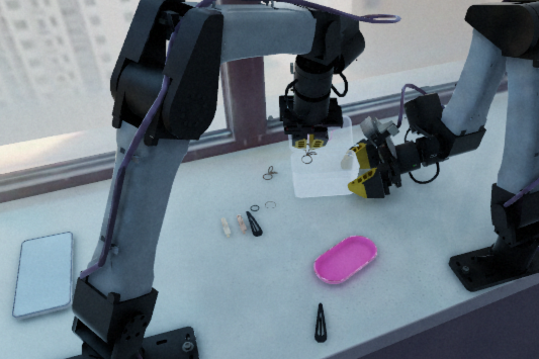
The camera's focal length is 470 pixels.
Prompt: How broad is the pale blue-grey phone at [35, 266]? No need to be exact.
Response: 3 in

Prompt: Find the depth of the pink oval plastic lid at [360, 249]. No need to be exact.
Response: 32 in

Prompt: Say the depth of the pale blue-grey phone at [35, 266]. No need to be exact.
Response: 29 in

